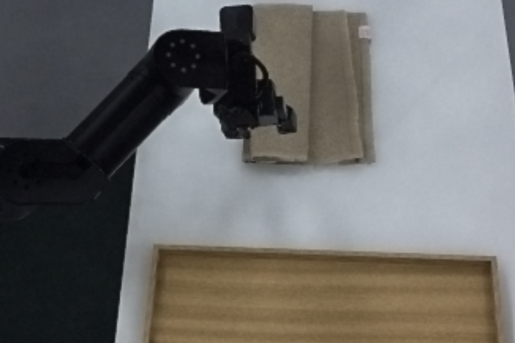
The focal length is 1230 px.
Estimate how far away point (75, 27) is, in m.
3.280
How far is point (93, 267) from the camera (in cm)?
240.2
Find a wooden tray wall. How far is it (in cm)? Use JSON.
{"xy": [316, 256], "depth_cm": 178.9}
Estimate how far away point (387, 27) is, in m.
2.089
